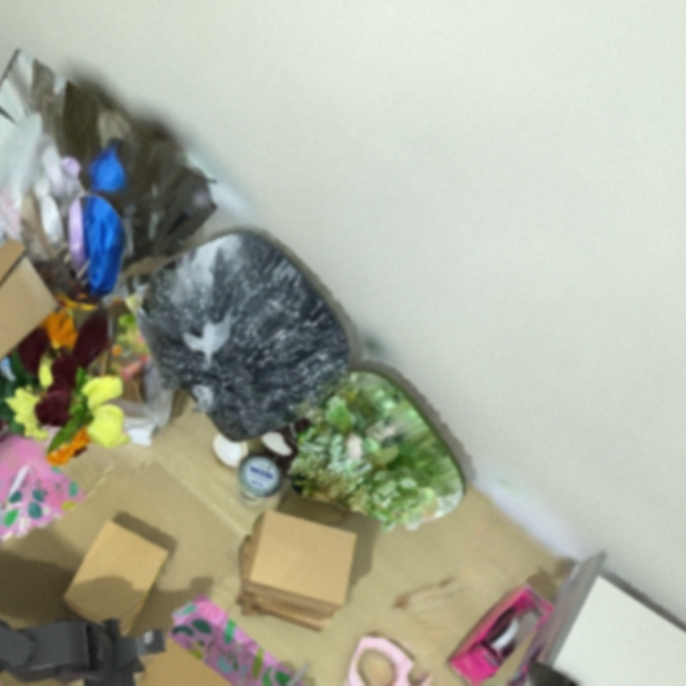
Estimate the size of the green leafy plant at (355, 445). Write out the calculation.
Actual size ≈ 26.2 cm
Opposite edges: (316, 392), (417, 527)
Apparent size = √((417 - 316)² + (527 - 392)²) = 169 px
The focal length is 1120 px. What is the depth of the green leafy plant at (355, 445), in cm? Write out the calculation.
Depth = focal length · actual size / apparent size = 1120 · 26.2 / 169 = 173.6 cm
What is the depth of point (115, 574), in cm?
174.3
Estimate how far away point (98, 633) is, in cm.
151.2
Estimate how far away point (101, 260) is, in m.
1.746
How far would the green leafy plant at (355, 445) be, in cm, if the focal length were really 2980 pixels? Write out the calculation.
Depth = focal length · actual size / apparent size = 2980 · 26.2 / 169 = 462.0 cm
